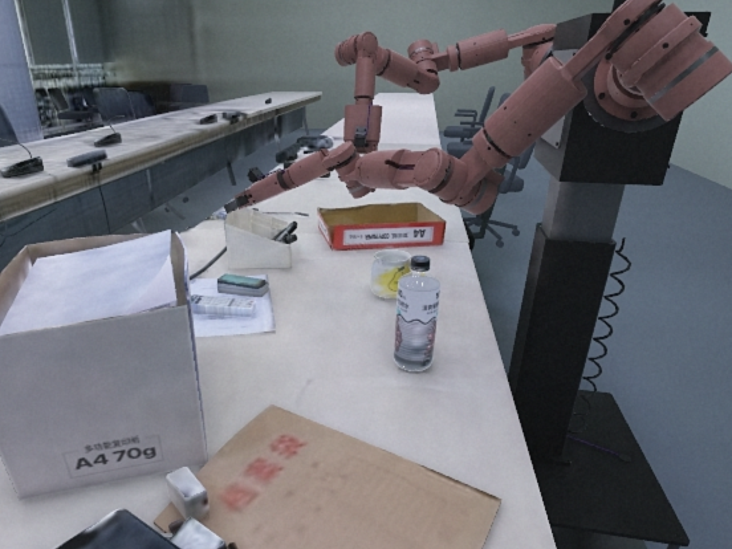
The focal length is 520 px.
1. From this vantage point, how far off is the white cardboard paper box at (105, 425)?
Looks like 0.579 meters.
2. What's the depth to the spot at (535, 304)?
Roughly 1.223 meters.
3. For the log: distance between the small white open box at (243, 248) and the clear water bottle at (414, 288)?
Straight line: 0.595 meters.
4. Work out how far the clear water bottle at (414, 288) is from the camera's viewpoint.
0.831 meters or so.
